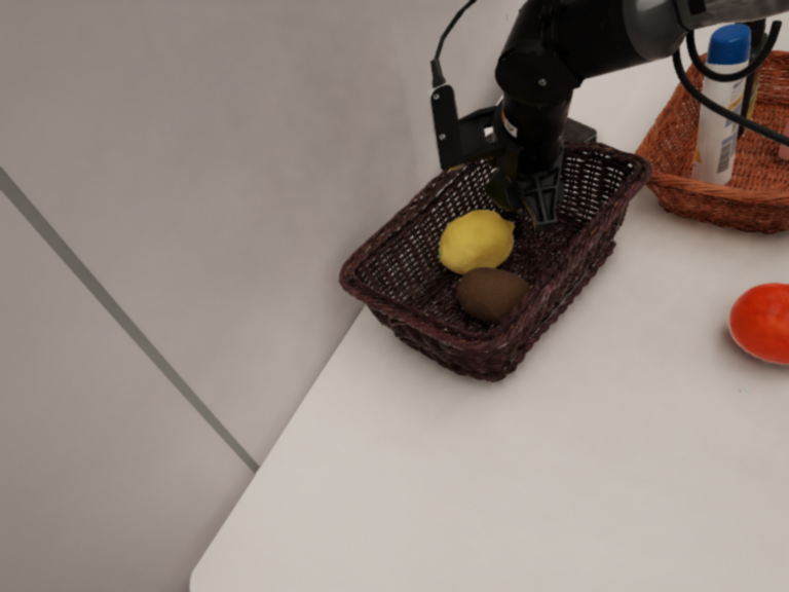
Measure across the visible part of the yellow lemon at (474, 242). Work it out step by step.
Actual span: about 8.1 cm
Edges: (439, 242), (513, 242)
Apparent span = 513 - 439 = 74 px
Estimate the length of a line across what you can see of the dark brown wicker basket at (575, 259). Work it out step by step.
Actual span: about 20.3 cm
Edges: (436, 175), (577, 295)
Apparent span = sqrt((577 - 436)^2 + (295 - 175)^2) = 185 px
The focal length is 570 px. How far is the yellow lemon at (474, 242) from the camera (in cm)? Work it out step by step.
Distance from the camera = focal length * actual span / apparent span = 570 * 8.1 / 74 = 62.4 cm
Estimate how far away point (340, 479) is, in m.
0.528
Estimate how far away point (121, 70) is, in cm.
34.9
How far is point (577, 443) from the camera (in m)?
0.502
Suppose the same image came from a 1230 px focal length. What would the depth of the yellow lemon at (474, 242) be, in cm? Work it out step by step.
Distance from the camera = focal length * actual span / apparent span = 1230 * 8.1 / 74 = 134.6 cm
